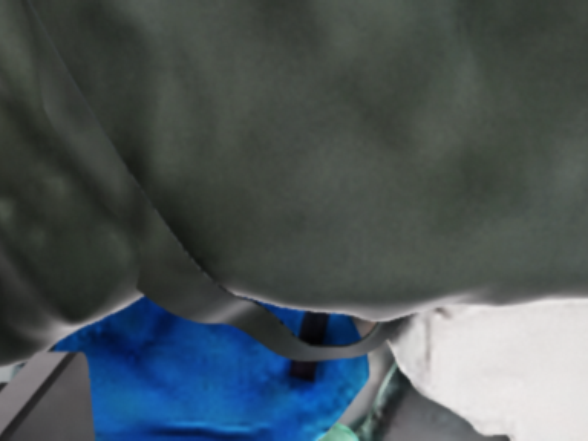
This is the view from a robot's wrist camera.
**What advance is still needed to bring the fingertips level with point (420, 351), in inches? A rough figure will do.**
around 6 inches

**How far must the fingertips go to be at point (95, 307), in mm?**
around 135 millimeters

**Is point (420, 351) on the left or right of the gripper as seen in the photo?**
right

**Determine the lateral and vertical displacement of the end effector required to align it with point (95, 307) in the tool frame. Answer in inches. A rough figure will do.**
left by 3 inches / down by 1 inch

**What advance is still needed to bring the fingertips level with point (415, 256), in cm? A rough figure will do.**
around 12 centimeters

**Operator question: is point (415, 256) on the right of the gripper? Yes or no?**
yes

